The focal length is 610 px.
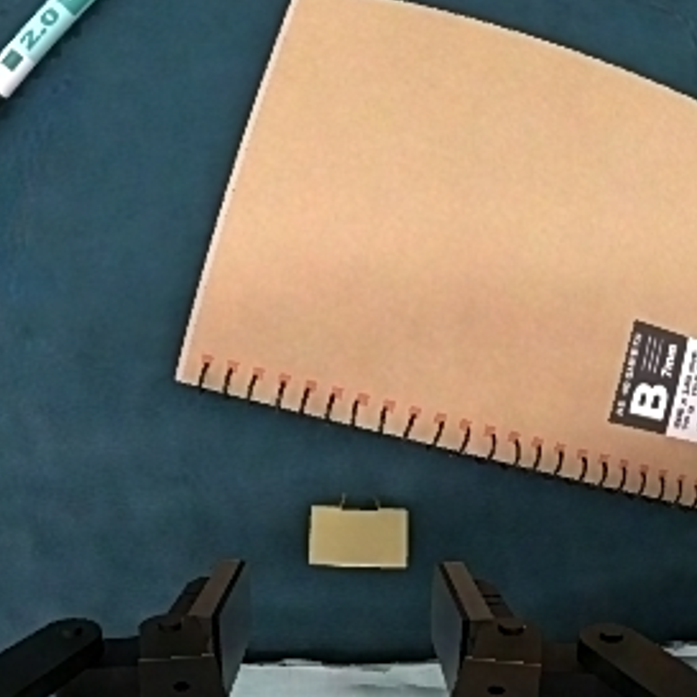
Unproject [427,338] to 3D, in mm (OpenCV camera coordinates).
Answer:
(25, -3, 191)

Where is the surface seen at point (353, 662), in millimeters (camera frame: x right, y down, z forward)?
(2, 114, 200)

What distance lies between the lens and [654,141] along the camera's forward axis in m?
0.19

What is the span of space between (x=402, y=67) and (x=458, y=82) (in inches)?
0.77

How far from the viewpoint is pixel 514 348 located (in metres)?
0.19

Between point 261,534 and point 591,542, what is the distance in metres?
0.12

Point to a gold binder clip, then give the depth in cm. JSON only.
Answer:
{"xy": [338, 539], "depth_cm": 19.1}

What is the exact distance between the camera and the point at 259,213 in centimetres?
19.0

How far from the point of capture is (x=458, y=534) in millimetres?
201

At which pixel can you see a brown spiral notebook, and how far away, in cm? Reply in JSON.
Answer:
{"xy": [509, 213], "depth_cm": 19.1}

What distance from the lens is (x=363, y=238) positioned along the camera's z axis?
0.19 m

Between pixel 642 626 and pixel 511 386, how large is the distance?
115mm

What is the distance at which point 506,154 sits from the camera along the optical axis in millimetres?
191

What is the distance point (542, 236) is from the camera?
0.19m

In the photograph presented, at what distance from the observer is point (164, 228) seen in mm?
199

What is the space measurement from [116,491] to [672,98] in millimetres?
249
